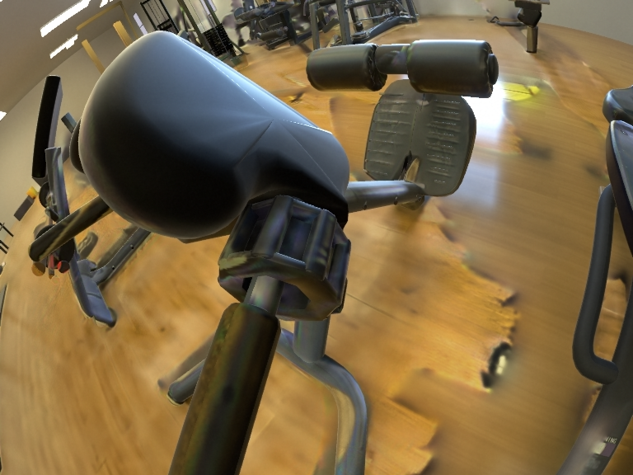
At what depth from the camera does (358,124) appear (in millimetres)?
1437

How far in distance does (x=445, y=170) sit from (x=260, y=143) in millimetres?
802

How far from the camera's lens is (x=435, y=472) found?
46.2 centimetres

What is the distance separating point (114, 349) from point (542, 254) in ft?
5.477

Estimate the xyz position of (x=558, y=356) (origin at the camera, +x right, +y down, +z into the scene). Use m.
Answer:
(0.599, 0.295, 0.504)

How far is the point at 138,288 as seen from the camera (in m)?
1.213

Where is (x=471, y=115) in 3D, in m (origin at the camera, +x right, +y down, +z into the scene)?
(0.496, -0.391, 0.785)

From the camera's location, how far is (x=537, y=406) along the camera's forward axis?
0.458m

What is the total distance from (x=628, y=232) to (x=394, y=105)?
0.842 m

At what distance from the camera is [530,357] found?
1.767 ft

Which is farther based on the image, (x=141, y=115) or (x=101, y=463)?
(x=101, y=463)

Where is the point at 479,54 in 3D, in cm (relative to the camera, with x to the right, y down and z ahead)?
(34.9, -39.1, 47.1)

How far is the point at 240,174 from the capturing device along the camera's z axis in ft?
0.450

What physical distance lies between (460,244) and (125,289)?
149.1 centimetres

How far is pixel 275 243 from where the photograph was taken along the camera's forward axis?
6.63 inches

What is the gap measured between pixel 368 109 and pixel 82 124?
5.274ft

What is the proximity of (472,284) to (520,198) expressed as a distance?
389 mm

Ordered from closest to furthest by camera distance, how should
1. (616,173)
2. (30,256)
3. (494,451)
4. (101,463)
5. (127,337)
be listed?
(616,173) < (30,256) < (494,451) < (101,463) < (127,337)

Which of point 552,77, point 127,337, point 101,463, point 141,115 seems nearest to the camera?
point 141,115

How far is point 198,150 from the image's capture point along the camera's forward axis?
4.57 inches

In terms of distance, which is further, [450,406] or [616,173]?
[450,406]

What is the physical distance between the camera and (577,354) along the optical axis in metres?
0.364
